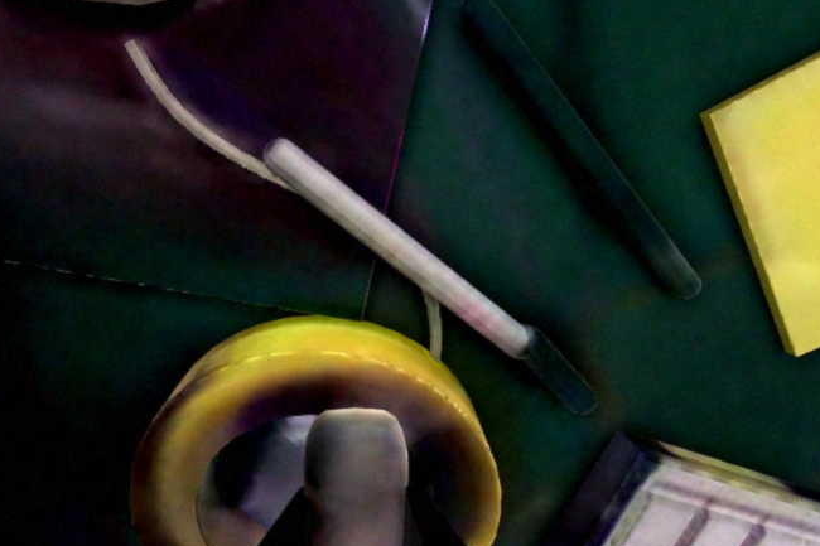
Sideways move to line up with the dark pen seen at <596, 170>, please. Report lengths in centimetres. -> right 5.6 cm
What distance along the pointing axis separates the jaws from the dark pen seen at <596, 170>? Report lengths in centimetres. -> ~2.7 cm
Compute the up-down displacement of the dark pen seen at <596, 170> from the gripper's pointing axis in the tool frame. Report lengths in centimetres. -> up 7.2 cm
